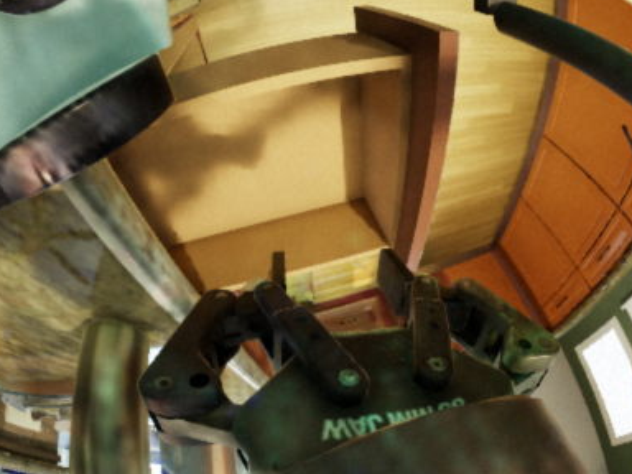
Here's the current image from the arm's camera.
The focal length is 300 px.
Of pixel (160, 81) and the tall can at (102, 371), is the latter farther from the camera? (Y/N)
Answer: Y
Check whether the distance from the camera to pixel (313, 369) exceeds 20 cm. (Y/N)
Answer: N
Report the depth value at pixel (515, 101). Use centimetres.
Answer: About 121.6 cm.
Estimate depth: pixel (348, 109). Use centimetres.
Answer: Its depth is about 30.8 cm.
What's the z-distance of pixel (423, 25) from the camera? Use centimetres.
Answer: 16.0 cm from the camera.
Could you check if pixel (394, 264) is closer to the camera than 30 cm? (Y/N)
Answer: Y
